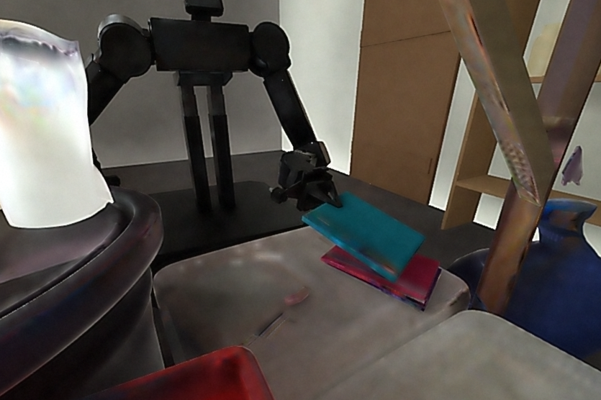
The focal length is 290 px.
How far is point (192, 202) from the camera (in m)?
1.216
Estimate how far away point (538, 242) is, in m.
0.599
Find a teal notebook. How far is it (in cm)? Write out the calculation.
Location: (385, 241)
Endpoints: (325, 203), (410, 260)
Apparent span = √((410 − 325)² + (260 − 203)²) = 102 px
True span ≈ 20.3 cm
Depth = focal length × true span / apparent span = 290 × 20.3 / 102 = 57.7 cm
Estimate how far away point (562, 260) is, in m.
0.538
